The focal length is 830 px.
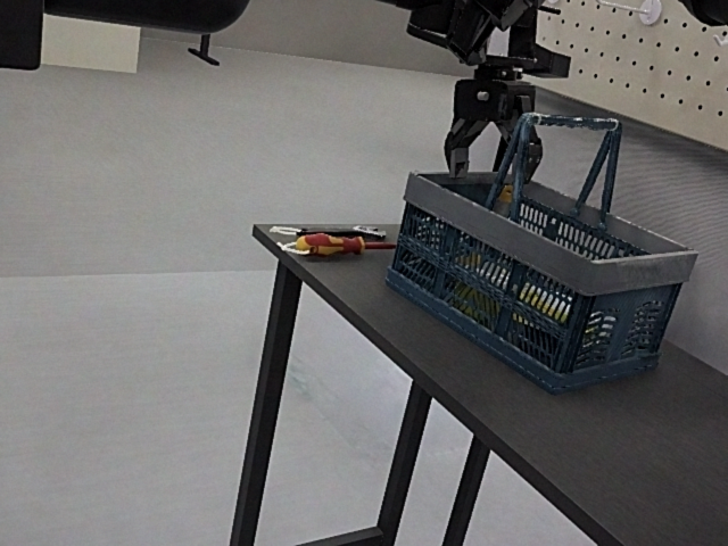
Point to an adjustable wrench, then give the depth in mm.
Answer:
[362, 232], 1231 mm

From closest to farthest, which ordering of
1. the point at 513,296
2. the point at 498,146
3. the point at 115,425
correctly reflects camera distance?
the point at 513,296, the point at 498,146, the point at 115,425

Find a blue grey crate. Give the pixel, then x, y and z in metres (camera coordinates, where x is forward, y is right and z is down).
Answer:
(615,290), at (0.863, 0.261, 0.018)

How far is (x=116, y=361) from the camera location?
2.454m

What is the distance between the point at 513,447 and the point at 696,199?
0.477 metres

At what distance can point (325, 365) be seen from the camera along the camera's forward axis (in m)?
2.687

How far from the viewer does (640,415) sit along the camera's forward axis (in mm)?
877

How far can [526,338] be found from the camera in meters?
0.909

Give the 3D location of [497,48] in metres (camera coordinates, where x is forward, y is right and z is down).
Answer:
(1.349, 0.217, -0.364)

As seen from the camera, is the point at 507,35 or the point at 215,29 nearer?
the point at 215,29

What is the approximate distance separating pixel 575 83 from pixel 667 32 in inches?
6.20

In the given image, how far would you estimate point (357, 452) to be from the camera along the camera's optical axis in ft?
7.413

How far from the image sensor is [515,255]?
901 millimetres

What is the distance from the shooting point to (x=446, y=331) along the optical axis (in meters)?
0.981

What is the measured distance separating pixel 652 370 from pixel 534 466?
32.0 cm

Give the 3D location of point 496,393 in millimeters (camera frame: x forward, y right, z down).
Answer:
(860, 137, 124)

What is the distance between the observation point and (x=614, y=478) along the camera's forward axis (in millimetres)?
750

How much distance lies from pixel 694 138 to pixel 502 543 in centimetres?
130.1

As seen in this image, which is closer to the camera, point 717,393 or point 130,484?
point 717,393
